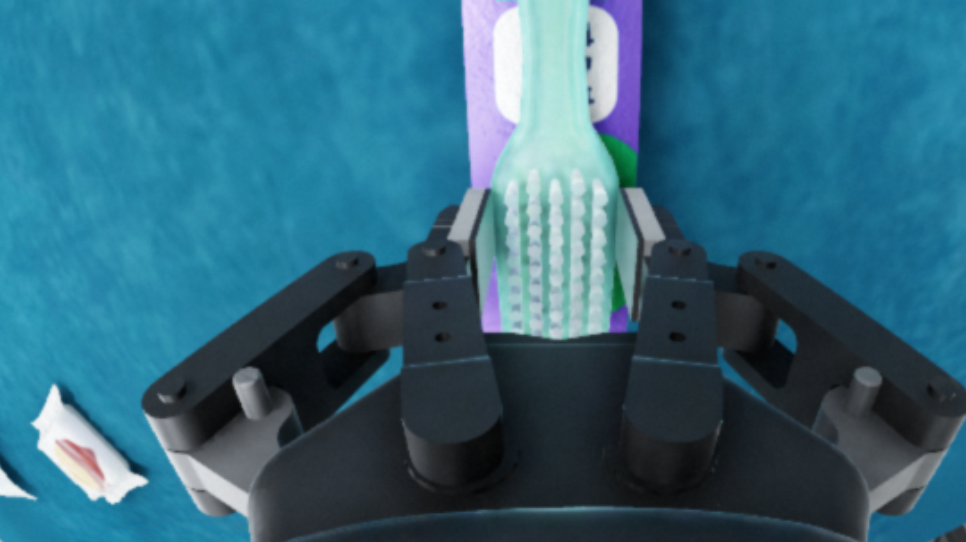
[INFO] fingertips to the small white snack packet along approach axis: 35 mm
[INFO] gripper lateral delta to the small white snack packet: Left by 353 mm
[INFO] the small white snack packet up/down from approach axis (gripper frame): Down by 194 mm
